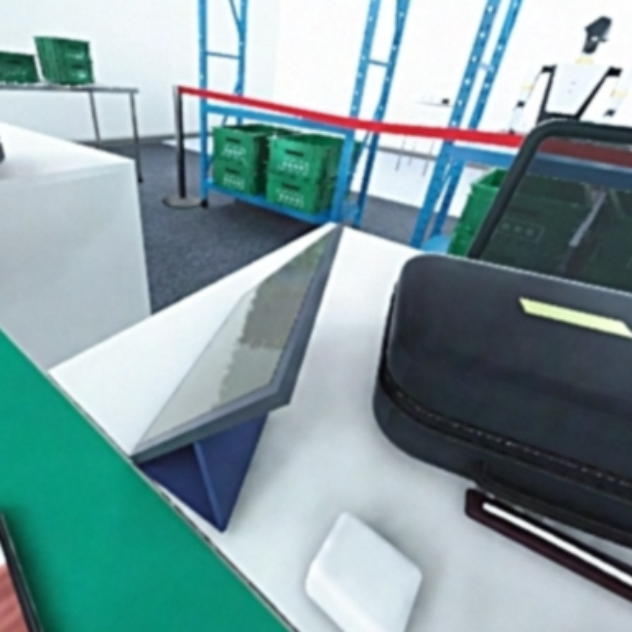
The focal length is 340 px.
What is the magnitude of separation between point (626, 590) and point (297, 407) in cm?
21.0

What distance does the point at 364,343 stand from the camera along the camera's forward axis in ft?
1.278

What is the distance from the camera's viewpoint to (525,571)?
245 millimetres

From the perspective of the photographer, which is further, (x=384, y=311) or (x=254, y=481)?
(x=384, y=311)

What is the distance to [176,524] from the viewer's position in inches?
8.29

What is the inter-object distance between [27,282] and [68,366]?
0.700m

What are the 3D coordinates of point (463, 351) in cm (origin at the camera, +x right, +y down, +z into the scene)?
(9.0, 1.9, 24.9)

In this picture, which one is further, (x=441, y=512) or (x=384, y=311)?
(x=384, y=311)

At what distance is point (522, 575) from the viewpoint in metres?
0.243

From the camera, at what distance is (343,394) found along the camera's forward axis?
325 mm

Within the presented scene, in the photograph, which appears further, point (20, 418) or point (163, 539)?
point (20, 418)

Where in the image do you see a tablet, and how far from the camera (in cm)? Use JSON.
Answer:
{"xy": [231, 371], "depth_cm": 21.2}

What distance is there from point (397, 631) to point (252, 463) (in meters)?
0.117

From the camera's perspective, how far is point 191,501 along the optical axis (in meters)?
0.223

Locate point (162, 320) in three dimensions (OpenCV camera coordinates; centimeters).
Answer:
(-17.6, 0.1, 35.7)

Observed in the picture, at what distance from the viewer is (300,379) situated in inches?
12.95

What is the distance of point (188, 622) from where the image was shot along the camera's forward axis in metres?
0.180

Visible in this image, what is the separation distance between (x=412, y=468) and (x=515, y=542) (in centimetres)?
6.6

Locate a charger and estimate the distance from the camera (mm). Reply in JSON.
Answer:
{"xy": [367, 603], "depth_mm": 186}
